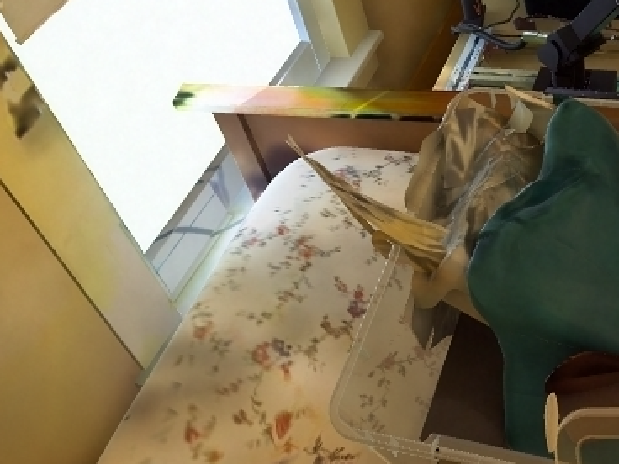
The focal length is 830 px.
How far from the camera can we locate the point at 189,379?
1308mm

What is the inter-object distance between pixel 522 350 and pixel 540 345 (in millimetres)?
28

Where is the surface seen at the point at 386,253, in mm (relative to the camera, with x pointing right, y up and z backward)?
(100, -27, -1071)

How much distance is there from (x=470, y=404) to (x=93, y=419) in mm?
814

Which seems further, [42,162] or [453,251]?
[42,162]

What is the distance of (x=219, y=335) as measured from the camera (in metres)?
1.35

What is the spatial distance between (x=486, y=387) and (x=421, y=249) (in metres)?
0.22

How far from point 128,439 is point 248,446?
187 mm

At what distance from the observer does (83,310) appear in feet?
5.09

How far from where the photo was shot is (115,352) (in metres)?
1.64

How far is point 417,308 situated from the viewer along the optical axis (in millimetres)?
1092

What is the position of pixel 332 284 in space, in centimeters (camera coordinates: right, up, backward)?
(3.9, -8.4, -135.3)

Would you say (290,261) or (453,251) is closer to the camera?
(453,251)

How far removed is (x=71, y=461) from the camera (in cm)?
159.3

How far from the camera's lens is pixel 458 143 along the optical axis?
1.09 m

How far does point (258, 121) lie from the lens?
66.08 inches
